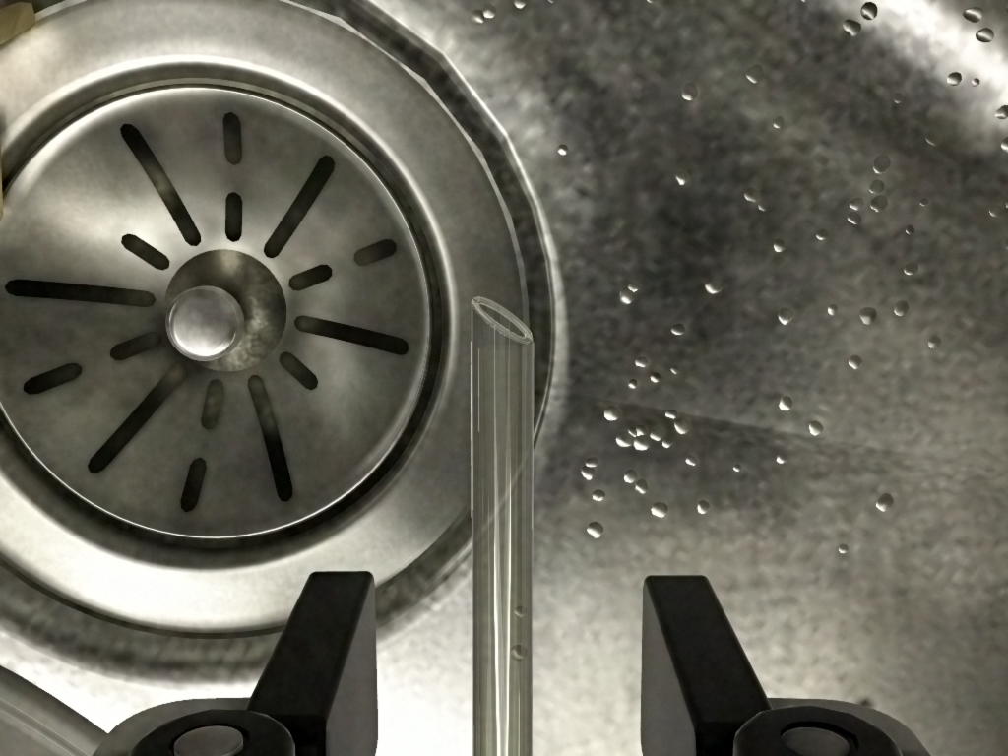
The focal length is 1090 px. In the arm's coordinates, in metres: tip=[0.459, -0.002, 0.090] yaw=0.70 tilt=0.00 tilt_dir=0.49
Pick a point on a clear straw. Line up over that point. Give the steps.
Clear straw: pixel (490, 497)
Spot straight below the gripper: (508, 521)
Gap right in the picture ≈ -0.002 m
Gap up in the picture ≈ 0.003 m
Picture right, in the arm's axes = (cos(yaw), sin(yaw)) = (cos(0.70), sin(0.70)) = (0.765, 0.644)
Picture up, in the arm's axes = (-sin(yaw), cos(yaw)) = (-0.644, 0.765)
Move = gap right × picture right + gap up × picture up = -0.002 × (0.765, 0.644) + 0.003 × (-0.644, 0.765) = (-0.003, 0.001) m
New position = tip + move = (0.459, -0.002) + (-0.003, 0.001) = (0.456, -0.001) m
Distance to move = √((-0.003)² + 0.001²) = 0.003 m
Lined up already (within 0.02 m)? 0.003 < 0.02, so yes
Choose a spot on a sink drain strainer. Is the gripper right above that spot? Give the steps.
Sink drain strainer: pixel (200, 334)
Spot straight below the gripper: (508, 521)
Gap right in the picture ≈ -0.053 m
Gap up in the picture ≈ 0.029 m
Picture right, in the arm's axes = (cos(yaw), sin(yaw)) = (cos(0.70), sin(0.70)) = (0.765, 0.644)
Picture up, in the arm's axes = (-sin(yaw), cos(yaw)) = (-0.644, 0.765)
Move = gap right × picture right + gap up × picture up = -0.053 × (0.765, 0.644) + 0.029 × (-0.644, 0.765) = (-0.059, -0.012) m
New position = tip + move = (0.459, -0.002) + (-0.059, -0.012) = (0.400, -0.014) m
Distance to move = √((-0.059)² + (-0.012)²) = 0.060 m
Lined up (within 0.02 m)? 0.060 ≥ 0.02, so no
